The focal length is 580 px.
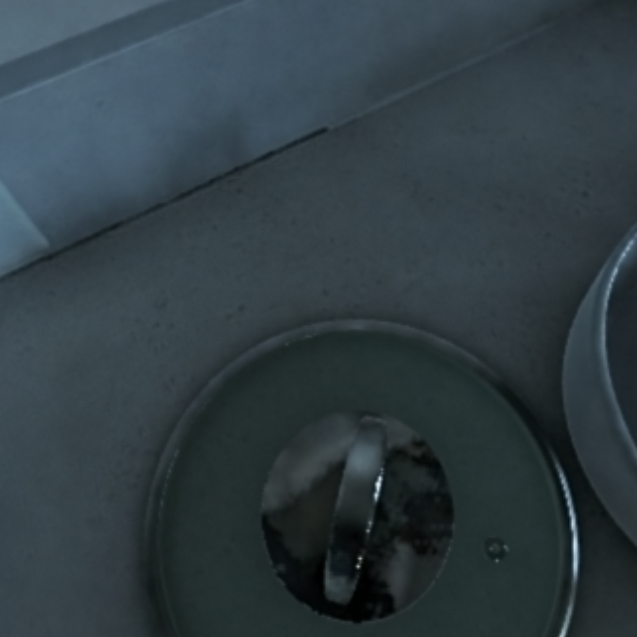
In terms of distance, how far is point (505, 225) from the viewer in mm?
313

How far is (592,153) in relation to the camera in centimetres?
33.3

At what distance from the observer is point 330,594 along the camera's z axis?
20.4cm

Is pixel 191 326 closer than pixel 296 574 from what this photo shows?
No

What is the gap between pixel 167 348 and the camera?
28.3cm

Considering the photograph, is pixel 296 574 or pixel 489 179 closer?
pixel 296 574

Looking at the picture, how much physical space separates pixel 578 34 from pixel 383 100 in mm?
138

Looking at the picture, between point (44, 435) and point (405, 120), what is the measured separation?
260 mm

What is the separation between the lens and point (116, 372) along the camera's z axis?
0.278 m

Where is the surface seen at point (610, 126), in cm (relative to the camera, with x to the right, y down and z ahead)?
(16.9, -11.4, 34.1)

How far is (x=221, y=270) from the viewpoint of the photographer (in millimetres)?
300

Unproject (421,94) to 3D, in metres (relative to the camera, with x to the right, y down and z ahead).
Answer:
(0.062, -0.138, 0.350)

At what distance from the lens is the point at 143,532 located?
0.249m

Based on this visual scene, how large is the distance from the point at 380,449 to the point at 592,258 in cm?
17.4

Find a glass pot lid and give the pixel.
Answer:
(360,481)

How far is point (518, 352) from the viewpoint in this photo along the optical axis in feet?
0.933

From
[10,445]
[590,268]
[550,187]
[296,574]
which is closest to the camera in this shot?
[296,574]

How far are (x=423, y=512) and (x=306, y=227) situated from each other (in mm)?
157
